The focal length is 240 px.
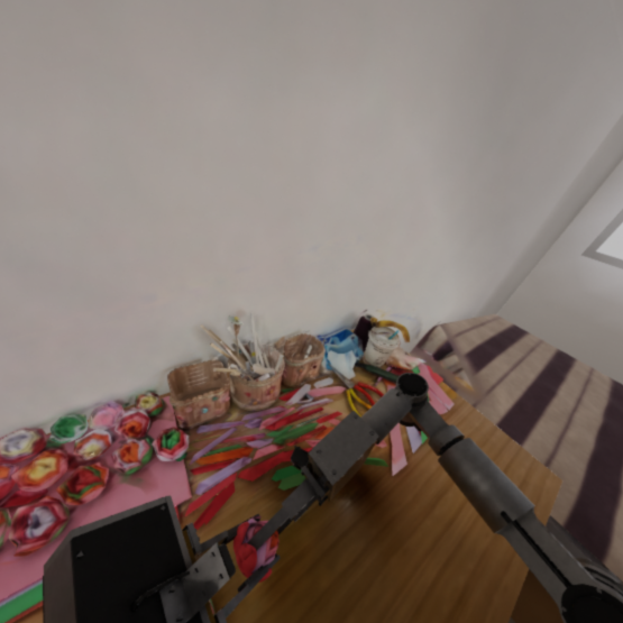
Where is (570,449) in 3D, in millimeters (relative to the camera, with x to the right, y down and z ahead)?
(967, 532, 839)

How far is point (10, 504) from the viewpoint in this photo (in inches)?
12.23

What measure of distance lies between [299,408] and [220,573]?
1.189 ft

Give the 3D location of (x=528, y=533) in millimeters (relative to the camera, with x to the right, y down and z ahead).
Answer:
(250, 261, 253)

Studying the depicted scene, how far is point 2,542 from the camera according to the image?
277 millimetres

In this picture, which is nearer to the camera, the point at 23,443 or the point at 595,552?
the point at 23,443

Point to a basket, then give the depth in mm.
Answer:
(210, 392), 432 mm

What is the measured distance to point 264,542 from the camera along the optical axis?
24.5cm

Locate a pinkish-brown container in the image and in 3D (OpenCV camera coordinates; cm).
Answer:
(301,374), at (-2.2, 16.6, 56.8)

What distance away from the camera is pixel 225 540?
24.1 cm

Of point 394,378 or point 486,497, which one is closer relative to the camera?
point 486,497

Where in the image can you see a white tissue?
(345, 363)

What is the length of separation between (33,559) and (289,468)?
34.4cm

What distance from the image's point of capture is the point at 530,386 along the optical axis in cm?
106.9

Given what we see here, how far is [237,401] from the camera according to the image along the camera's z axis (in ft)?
1.661

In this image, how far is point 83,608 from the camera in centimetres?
14.1

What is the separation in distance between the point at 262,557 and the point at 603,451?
1.353 meters

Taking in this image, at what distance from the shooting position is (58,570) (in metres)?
0.159

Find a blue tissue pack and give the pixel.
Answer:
[332,344]

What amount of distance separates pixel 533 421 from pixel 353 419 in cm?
109.8

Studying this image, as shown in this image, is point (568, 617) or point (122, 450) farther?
point (122, 450)
